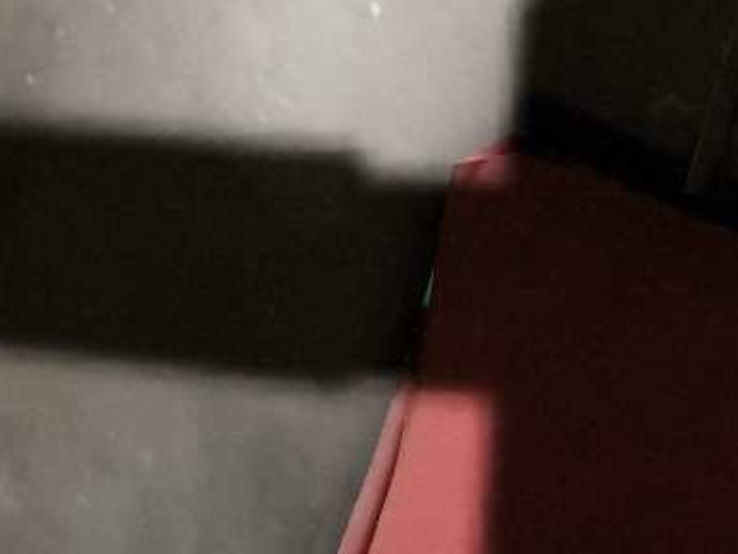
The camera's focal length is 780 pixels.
The depth at point column 50, row 487 is 20.3cm.
The depth at point column 625, row 386 is 17.4cm.
The depth at point column 69, row 372 is 19.6cm.
The depth at point column 121, row 286 is 19.1cm.
The depth at point column 110, row 277 is 19.1cm.
